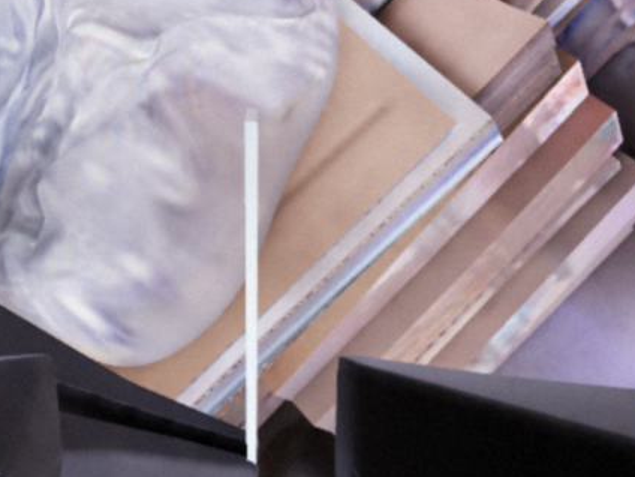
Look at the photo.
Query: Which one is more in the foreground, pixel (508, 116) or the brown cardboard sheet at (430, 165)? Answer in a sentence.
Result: The brown cardboard sheet at (430, 165) is closest.
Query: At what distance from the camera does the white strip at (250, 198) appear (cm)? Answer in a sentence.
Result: I'd say 11.7cm.
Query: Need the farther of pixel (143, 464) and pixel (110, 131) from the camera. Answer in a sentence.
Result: That would be pixel (110, 131).
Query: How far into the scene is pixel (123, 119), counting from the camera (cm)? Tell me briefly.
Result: 33.3cm or so.
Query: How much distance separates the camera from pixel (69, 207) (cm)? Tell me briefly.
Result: Around 32.0cm.
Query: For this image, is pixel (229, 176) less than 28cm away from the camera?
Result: No
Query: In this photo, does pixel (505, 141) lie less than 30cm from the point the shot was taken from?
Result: No
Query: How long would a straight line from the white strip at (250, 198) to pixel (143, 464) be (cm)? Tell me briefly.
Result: roughly 6.5cm
